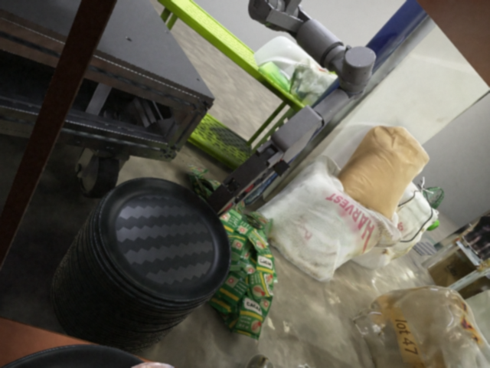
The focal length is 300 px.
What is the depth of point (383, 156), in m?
1.034
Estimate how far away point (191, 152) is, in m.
1.231
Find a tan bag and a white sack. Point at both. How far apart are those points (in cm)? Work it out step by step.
Tan bag: pixel (372, 179), depth ~ 101.8 cm
White sack: pixel (298, 231), depth ~ 106.2 cm
Difference across the image ~ 30.8 cm
Depth difference = 106.2 - 101.8 = 4.4 cm
Distance = sqrt(difference across the image**2 + depth difference**2) = sqrt(30.8**2 + 4.4**2) = 31.1 cm
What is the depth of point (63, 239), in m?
0.634
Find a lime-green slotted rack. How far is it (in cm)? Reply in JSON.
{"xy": [246, 64], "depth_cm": 101.2}
